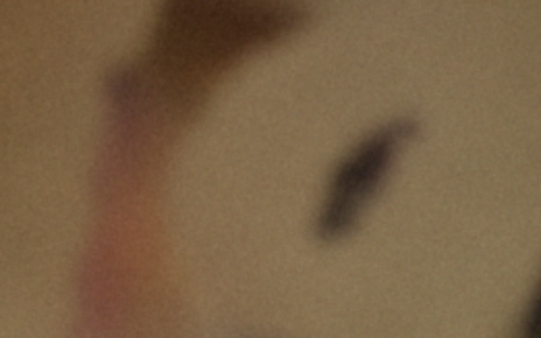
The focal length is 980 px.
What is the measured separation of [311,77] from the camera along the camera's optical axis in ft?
0.581

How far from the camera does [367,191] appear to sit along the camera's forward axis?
0.181 metres

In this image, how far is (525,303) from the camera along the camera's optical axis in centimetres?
18.6

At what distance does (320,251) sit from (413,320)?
2.3 cm

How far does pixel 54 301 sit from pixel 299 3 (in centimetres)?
7.2

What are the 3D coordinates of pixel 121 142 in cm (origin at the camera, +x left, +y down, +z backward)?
(2.7, -0.5, -17.9)

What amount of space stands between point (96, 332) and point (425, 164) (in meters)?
0.070

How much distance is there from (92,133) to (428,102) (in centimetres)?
6.1

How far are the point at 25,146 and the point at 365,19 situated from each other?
6.6 cm

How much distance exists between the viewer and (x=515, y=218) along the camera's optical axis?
0.183 meters

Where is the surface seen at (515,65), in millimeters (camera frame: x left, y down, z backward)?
(-45, -19, -177)

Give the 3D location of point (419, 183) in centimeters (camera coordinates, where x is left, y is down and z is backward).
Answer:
(-2.8, 0.3, -18.1)

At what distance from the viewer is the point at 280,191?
0.595ft

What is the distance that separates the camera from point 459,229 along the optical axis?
18.3cm

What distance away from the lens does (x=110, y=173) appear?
0.180 m

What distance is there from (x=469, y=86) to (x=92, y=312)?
8.2cm

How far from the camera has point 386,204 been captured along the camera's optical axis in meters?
0.182

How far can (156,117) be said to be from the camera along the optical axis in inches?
7.02
